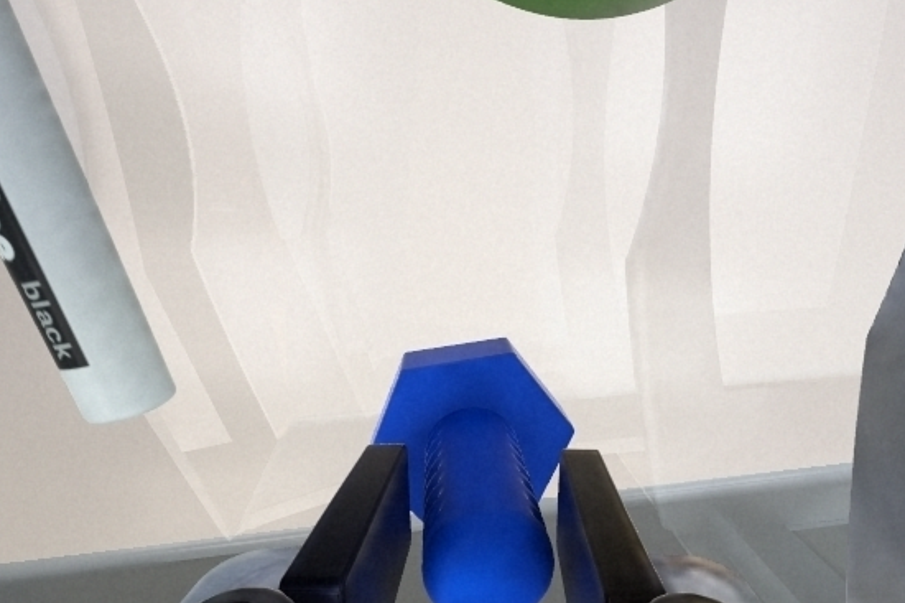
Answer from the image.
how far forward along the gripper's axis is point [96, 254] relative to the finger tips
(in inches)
0.6
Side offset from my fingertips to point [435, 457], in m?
left by 0.010
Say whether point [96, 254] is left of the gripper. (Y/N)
Y
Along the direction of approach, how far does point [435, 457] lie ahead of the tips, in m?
0.011
